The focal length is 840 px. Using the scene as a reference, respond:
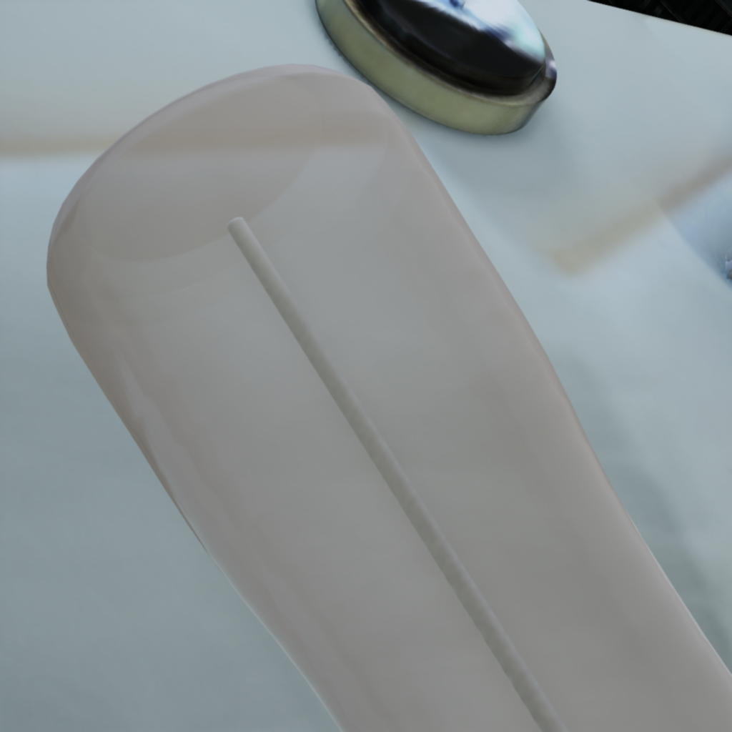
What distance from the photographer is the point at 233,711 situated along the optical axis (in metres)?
0.14

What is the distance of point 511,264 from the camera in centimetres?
24.9

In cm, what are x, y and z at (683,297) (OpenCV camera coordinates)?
(10.6, -2.3, 28.1)

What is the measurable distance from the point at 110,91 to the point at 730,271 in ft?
0.71

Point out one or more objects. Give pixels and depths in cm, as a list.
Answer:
- translucent container [395, 450]: 10.6 cm

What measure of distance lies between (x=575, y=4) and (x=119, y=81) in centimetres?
24.5

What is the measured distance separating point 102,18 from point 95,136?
4.7cm

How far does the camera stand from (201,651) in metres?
0.15

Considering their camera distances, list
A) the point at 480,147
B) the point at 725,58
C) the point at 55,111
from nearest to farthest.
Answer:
1. the point at 55,111
2. the point at 480,147
3. the point at 725,58

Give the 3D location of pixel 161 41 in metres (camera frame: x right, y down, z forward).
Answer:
(-0.057, -0.091, 0.234)

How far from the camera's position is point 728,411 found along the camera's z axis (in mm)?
256

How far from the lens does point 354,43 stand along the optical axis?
265mm

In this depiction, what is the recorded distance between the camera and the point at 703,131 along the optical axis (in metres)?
0.36

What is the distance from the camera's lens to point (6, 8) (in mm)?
214

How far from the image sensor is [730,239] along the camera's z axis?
31.9 centimetres

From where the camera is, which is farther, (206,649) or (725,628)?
(725,628)

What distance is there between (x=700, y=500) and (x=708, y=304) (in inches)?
3.37

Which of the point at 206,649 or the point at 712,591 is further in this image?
the point at 712,591
